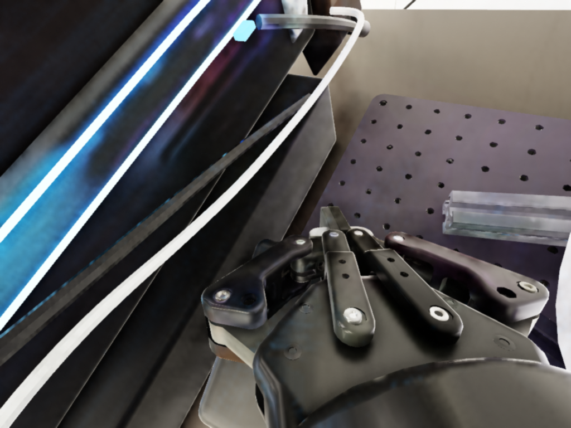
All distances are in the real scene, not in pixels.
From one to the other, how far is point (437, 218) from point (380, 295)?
138 millimetres

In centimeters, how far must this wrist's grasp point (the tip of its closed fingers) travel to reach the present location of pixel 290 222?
7.0

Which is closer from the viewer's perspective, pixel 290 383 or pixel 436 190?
pixel 290 383

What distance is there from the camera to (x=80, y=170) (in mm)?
100

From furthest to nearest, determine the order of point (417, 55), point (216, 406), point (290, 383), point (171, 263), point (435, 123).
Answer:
1. point (417, 55)
2. point (435, 123)
3. point (171, 263)
4. point (216, 406)
5. point (290, 383)

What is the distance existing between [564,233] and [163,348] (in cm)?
25.2

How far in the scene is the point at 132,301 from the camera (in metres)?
0.155

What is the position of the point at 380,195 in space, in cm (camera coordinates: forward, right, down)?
(21.4, 8.4, -1.6)

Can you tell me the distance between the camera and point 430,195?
0.662ft

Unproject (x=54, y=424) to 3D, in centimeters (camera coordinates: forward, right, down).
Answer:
(13.9, -13.2, 12.0)

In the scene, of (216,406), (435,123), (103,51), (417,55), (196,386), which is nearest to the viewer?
(103,51)

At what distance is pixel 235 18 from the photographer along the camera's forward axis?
0.444 feet

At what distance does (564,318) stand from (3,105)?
25.2 centimetres

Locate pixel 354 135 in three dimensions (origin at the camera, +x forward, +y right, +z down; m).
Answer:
(0.247, 0.070, -0.080)

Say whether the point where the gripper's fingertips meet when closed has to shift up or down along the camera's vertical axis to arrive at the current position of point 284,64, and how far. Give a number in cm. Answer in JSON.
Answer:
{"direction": "up", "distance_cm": 12.6}

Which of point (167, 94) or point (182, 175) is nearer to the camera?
point (167, 94)

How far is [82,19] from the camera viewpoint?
96 millimetres

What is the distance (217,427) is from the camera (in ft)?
0.441

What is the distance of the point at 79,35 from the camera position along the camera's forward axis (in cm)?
9.8

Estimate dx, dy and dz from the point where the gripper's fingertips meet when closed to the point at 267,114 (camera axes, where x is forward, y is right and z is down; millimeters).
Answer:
(28, -45, -85)

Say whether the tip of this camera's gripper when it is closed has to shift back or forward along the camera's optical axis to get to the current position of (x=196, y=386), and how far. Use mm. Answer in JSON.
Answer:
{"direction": "forward", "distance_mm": 21}

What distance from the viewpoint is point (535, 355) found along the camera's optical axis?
0.218ft

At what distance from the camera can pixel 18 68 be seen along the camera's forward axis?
0.086m

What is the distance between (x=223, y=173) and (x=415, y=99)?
0.204 m

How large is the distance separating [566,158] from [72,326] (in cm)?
34.5

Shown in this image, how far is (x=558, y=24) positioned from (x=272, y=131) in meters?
0.318

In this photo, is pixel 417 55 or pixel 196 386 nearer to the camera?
pixel 196 386
